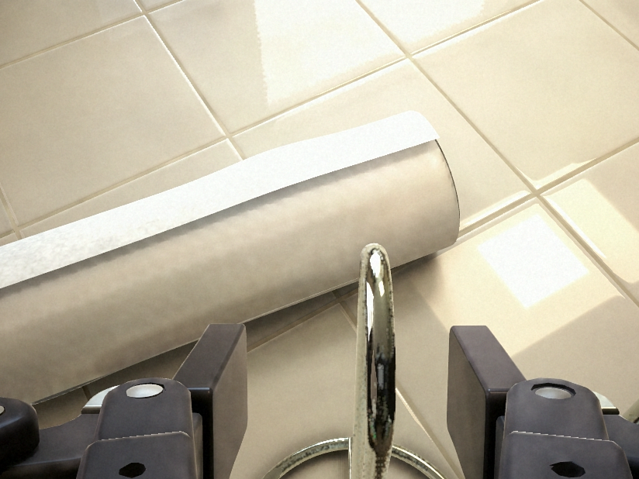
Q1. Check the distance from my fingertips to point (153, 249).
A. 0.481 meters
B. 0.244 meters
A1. B.

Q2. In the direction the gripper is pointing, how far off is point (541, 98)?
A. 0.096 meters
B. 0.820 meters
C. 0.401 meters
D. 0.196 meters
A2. C.

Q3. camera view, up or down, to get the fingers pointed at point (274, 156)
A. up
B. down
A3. A.

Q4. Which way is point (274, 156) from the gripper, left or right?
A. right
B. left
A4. B.

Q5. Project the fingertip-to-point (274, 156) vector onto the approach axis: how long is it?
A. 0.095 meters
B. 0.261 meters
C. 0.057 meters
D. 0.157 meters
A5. B.

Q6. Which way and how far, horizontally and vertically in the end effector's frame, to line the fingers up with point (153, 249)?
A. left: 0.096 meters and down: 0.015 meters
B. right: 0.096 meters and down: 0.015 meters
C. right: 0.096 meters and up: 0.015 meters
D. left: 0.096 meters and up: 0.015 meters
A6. A.

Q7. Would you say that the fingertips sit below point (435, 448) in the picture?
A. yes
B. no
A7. B.

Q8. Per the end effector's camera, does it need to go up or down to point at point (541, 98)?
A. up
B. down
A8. A.

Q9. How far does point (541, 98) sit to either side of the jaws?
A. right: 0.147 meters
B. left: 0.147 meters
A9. A.

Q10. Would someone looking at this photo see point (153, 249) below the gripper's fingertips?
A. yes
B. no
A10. B.

